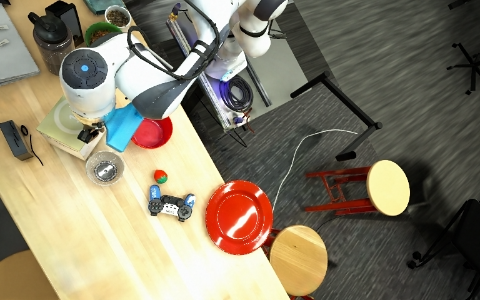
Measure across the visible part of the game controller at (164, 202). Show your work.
Actual size ≈ 13.9 cm
Edges: (149, 199), (192, 209)
Apparent size = √((192 − 149)² + (209 − 199)²) = 44 px
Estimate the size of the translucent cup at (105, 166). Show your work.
Actual size ≈ 9.4 cm
Edges: (105, 151), (105, 184)
Apparent size = 184 − 151 = 33 px
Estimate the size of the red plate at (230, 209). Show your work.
Actual size ≈ 25.9 cm
Edges: (239, 180), (239, 255)
Apparent size = 255 − 180 = 75 px
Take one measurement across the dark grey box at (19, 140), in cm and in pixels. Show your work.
Actual size ≈ 11.4 cm
Edges: (9, 120), (28, 158)
Apparent size = √((28 − 9)² + (158 − 120)²) = 42 px
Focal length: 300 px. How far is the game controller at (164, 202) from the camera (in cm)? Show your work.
Depth = focal length × actual size ÷ apparent size = 300 × 13.9 ÷ 44 = 94.8 cm
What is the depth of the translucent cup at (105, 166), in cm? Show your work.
Depth = focal length × actual size ÷ apparent size = 300 × 9.4 ÷ 33 = 85.5 cm
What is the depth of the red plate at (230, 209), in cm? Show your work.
Depth = focal length × actual size ÷ apparent size = 300 × 25.9 ÷ 75 = 103.6 cm
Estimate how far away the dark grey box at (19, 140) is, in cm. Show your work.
Depth = focal length × actual size ÷ apparent size = 300 × 11.4 ÷ 42 = 81.4 cm
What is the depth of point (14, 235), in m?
1.606
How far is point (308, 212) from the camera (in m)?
2.335
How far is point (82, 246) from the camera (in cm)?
87.6
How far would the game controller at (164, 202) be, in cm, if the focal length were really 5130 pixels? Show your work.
Depth = focal length × actual size ÷ apparent size = 5130 × 13.9 ÷ 44 = 1620.6 cm
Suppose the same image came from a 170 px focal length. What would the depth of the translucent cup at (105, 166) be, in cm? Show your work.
Depth = focal length × actual size ÷ apparent size = 170 × 9.4 ÷ 33 = 48.4 cm
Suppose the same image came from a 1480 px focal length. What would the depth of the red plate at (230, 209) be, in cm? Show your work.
Depth = focal length × actual size ÷ apparent size = 1480 × 25.9 ÷ 75 = 511.1 cm
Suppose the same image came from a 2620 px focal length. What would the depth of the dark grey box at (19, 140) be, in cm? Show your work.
Depth = focal length × actual size ÷ apparent size = 2620 × 11.4 ÷ 42 = 711.1 cm
